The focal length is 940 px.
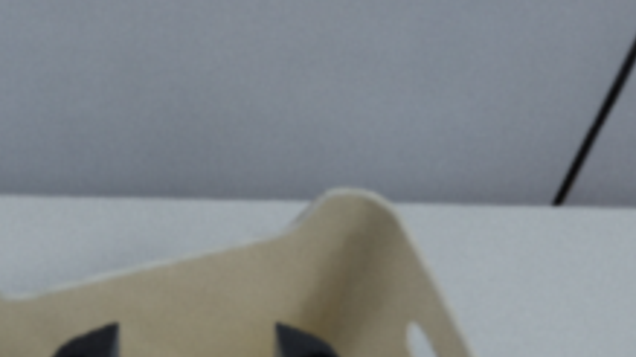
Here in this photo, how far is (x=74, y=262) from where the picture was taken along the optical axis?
0.35 metres

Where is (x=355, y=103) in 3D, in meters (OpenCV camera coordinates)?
(0.013, -0.027, 0.343)

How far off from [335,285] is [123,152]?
0.13 m

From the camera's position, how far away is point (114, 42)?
0.31 m

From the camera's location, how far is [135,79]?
0.33 meters

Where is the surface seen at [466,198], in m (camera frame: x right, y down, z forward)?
(0.060, 0.008, 0.396)

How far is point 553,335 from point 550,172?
0.07 meters

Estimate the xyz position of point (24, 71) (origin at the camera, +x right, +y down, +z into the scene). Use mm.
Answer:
(-102, -37, 317)

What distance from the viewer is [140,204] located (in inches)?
14.54

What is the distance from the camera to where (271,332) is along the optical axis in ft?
0.91

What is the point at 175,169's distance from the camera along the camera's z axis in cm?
36.7

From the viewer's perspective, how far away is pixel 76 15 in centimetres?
29.9

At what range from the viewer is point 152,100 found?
13.14 inches

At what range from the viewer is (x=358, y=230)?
244 millimetres
